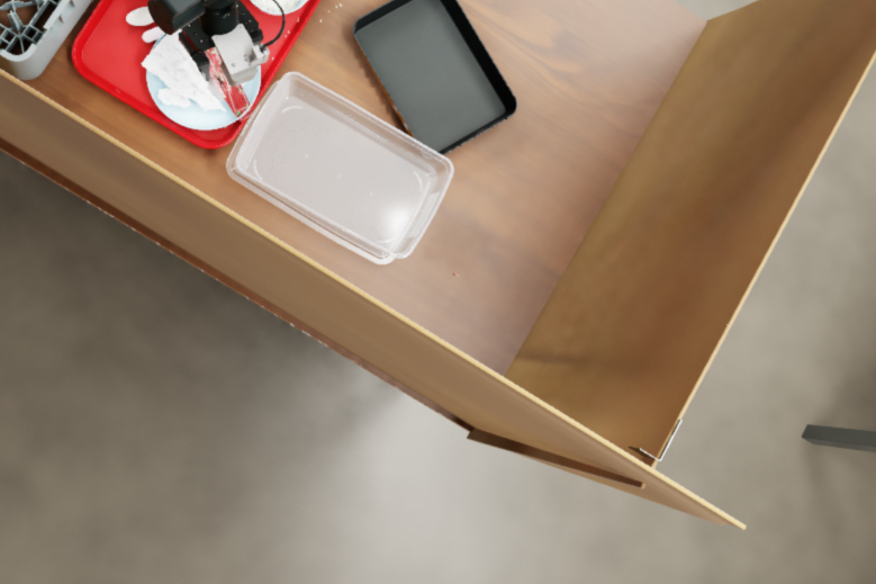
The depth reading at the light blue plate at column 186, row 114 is 6ft.
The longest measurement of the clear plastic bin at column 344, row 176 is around 1ft.
